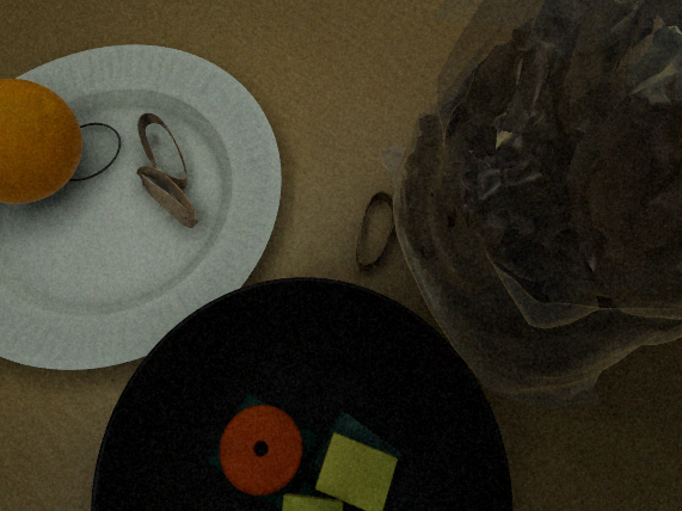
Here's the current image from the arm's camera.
- how wide would u say the orange ring block near (287, 435) is
I need it in cm. Tell me briefly.
- The orange ring block near (287, 435) is approximately 3.8 centimeters in width.
